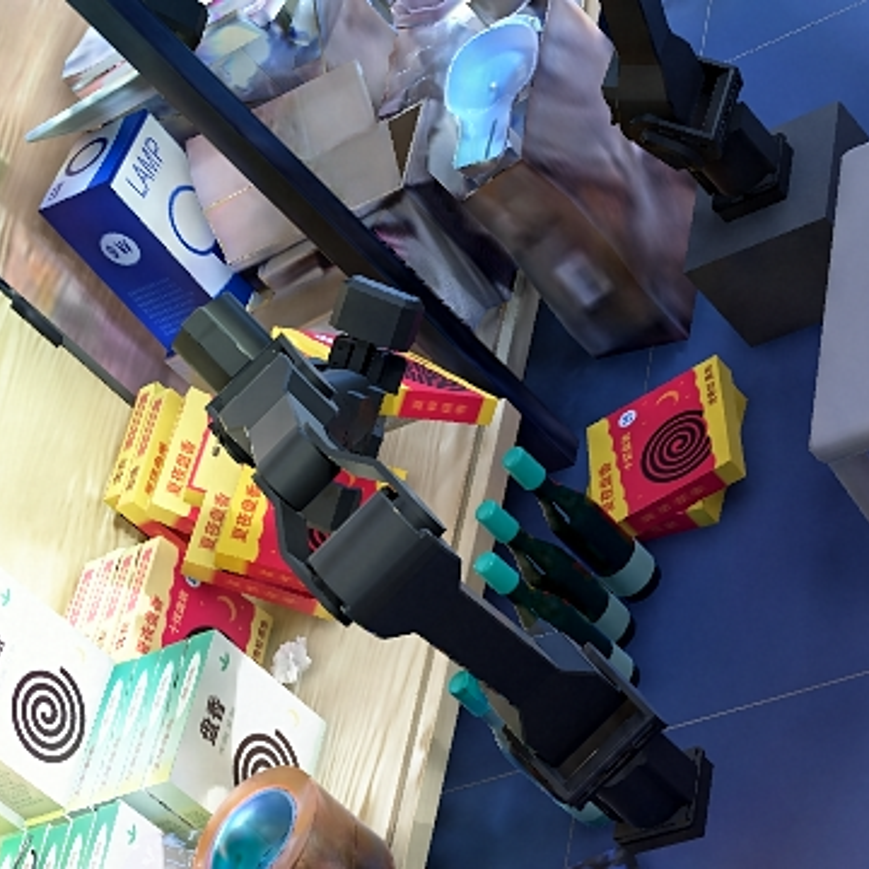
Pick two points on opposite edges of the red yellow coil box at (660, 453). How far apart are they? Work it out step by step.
Real span ≈ 13.9 cm
Endpoints: (591, 491), (735, 413)
Span in the image = √((735 - 591)² + (491 - 413)²) = 164 px
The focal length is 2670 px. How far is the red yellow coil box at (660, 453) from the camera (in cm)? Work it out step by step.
Depth = focal length · real span / span in the image = 2670 · 13.9 / 164 = 226.3 cm
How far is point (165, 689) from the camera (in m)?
2.07
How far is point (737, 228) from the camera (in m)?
2.23
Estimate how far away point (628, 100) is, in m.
2.15
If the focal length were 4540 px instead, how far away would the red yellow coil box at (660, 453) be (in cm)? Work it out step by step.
Depth = focal length · real span / span in the image = 4540 · 13.9 / 164 = 384.8 cm
